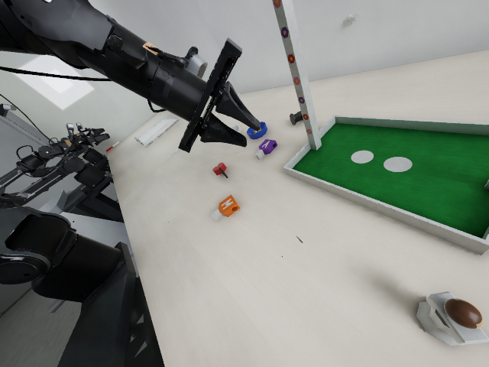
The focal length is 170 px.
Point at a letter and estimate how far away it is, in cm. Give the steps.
Location: (266, 144)
Edges: (257, 158), (273, 140)
Size in the image = √((273 − 257)² + (158 − 140)²) = 24 px
Real size ≈ 6.0 cm
Distance from the camera = focal length × real size / size in the image = 170 × 6.0 / 24 = 42.5 cm
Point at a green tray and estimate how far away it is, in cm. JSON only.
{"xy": [395, 170], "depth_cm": 23.5}
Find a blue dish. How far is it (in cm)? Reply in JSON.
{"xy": [250, 134], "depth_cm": 48.6}
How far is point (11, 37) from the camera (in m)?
0.152
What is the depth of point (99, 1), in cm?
103.9
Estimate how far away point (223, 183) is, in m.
0.411
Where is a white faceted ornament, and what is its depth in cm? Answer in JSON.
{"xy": [452, 326], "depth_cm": 11.6}
